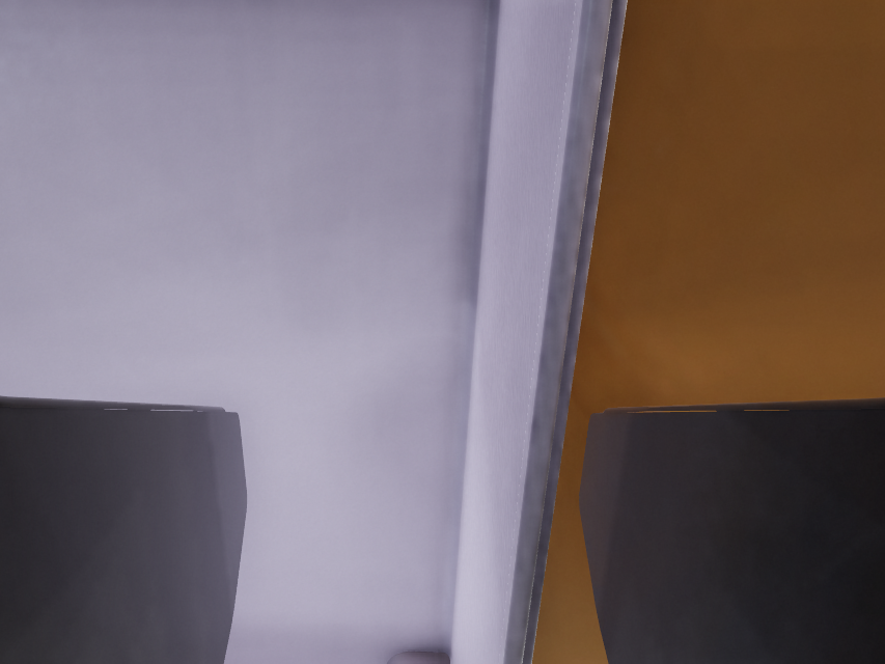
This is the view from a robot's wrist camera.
Hey, is point 573,518 within 0.9 inches of your fingertips right now? Yes or no? -> No
In the left-right direction, how far is point 780,102 from the fingers? Answer in inches. -> 1.4 inches to the right
Distance the end effector must still advance to come level with point 398,392? Answer in inches. -> 0.9 inches
Looking down the gripper's axis, how far ahead of the tips is point 780,102? Answer in inches. -> 0.9 inches
